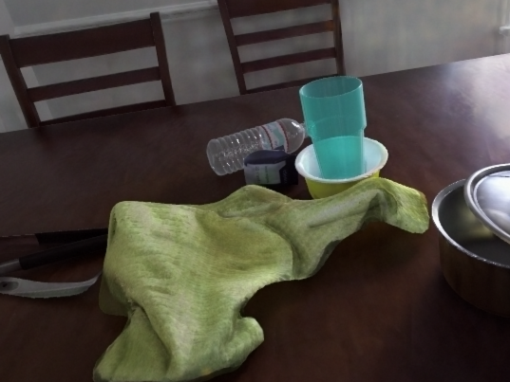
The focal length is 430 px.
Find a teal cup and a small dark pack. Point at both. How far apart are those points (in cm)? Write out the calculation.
Teal cup: pixel (329, 108), depth ~ 55.3 cm
Small dark pack: pixel (262, 162), depth ~ 65.9 cm
Offset across the image ~ 12.1 cm
Depth offset = 65.9 - 55.3 = 10.6 cm
Distance = sqrt(offset across the image**2 + depth offset**2) = sqrt(12.1**2 + 10.6**2) = 16.1 cm
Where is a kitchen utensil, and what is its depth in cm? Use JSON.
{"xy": [46, 290], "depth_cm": 51.6}
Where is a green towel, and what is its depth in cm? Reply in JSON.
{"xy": [191, 339], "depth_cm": 36.8}
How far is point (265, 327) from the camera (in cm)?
44.4
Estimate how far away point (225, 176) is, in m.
0.73
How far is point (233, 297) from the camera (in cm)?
41.6
